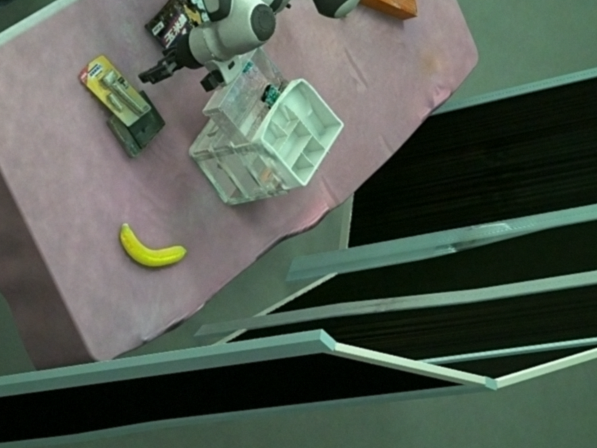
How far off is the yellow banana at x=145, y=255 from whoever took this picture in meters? about 4.37 m
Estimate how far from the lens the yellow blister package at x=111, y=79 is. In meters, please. about 4.37 m
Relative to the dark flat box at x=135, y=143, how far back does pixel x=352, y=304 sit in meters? about 0.77 m
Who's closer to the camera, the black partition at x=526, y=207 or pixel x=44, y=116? pixel x=44, y=116
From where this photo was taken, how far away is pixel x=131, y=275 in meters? about 4.37 m
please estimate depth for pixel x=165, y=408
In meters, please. about 3.96 m
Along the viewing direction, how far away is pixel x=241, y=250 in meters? about 4.63 m
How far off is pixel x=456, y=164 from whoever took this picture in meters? about 5.55 m
